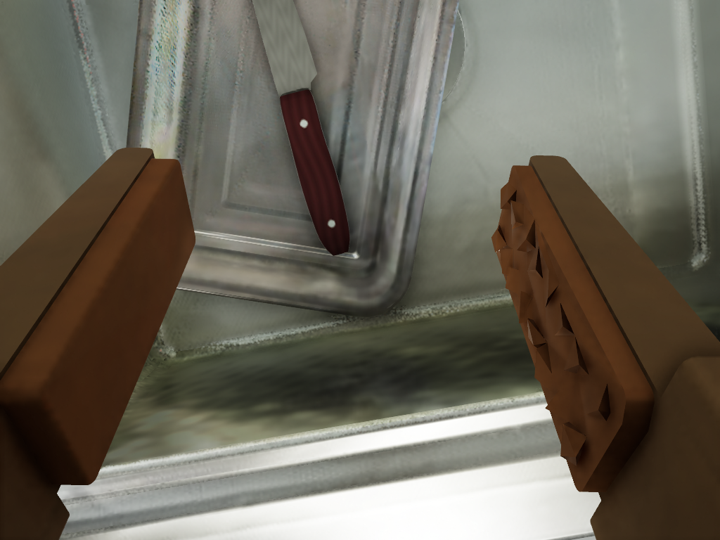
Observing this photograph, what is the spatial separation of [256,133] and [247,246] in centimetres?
8.2

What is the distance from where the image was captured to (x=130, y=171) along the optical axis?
0.058m

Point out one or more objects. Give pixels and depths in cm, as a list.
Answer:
- knife (309,141): 37.2 cm

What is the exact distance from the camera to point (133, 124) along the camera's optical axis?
351mm

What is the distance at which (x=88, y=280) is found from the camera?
0.044 m

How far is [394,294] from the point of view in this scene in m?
0.370

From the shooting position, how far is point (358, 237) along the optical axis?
39.6cm

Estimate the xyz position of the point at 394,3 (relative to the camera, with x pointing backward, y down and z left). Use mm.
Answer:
(-372, -186, -24)

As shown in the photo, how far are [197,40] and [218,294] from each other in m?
0.180

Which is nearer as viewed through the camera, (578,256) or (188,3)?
(578,256)

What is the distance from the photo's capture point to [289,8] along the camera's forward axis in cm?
36.9

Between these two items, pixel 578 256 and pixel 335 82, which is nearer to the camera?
pixel 578 256

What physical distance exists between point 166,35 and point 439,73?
0.183 metres

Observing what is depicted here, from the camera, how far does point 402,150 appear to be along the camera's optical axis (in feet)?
1.233

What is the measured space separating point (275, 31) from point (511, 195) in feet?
1.160

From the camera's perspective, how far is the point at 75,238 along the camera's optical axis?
0.158ft

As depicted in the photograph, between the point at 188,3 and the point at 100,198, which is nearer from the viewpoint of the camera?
the point at 100,198

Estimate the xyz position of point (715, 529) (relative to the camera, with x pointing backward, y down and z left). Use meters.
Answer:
(-0.030, 0.015, -0.020)
